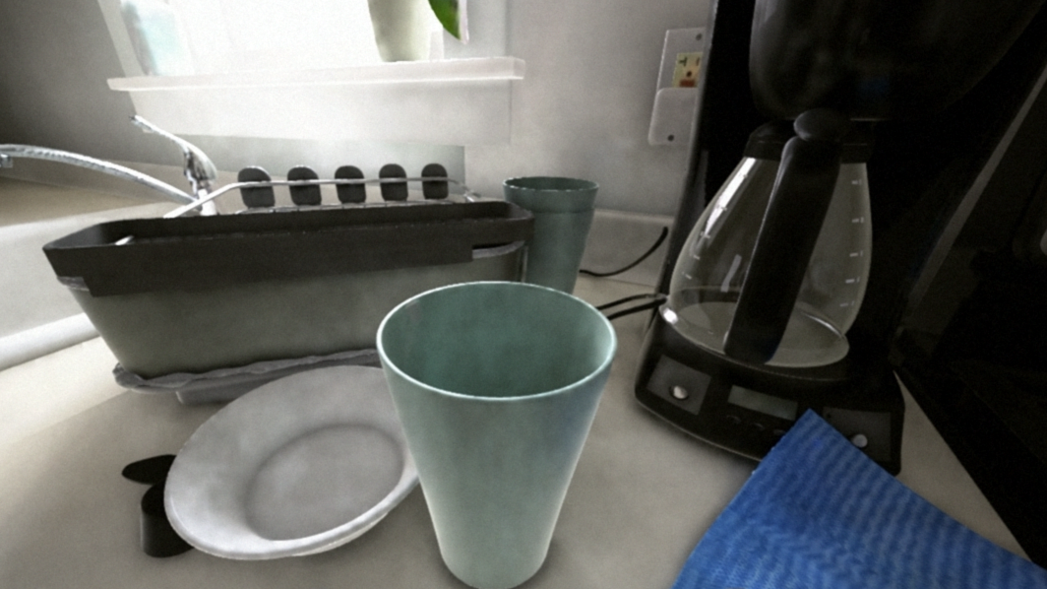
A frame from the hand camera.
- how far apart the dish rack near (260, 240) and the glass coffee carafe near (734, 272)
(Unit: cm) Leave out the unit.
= 31
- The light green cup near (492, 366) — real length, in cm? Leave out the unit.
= 11
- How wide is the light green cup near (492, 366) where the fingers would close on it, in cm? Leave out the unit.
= 7
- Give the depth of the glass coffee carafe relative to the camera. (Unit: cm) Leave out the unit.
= 27
